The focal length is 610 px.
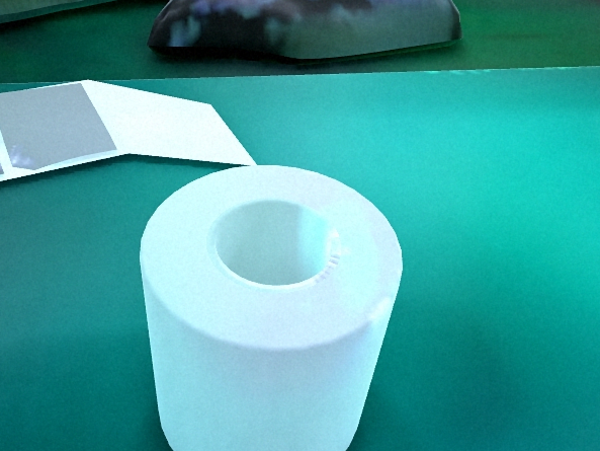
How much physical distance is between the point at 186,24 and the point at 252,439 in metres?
0.257

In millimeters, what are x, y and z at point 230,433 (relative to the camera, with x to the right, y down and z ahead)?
(-16, 46, 138)

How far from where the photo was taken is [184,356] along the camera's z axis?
12.6 cm

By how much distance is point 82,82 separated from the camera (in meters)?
0.287

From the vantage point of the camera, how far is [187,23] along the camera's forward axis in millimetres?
335

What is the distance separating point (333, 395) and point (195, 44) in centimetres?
25.6

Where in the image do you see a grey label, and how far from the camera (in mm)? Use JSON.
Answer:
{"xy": [36, 135], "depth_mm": 251}

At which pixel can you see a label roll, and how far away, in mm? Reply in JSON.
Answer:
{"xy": [237, 379], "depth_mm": 123}

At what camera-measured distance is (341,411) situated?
0.467 ft

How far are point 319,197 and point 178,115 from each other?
5.73 inches

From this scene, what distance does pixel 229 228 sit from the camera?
0.144 m

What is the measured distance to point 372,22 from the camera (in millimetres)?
358

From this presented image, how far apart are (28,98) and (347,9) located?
7.13 inches

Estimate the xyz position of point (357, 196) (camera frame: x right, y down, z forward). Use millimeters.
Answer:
(14, -7, 151)

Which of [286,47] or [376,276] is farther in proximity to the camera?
[286,47]

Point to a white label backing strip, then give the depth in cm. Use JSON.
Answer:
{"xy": [189, 127], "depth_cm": 26.9}

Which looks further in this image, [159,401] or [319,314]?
[159,401]

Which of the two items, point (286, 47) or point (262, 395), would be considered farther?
point (286, 47)

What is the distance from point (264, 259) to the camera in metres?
0.158

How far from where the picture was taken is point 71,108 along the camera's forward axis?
26.9cm
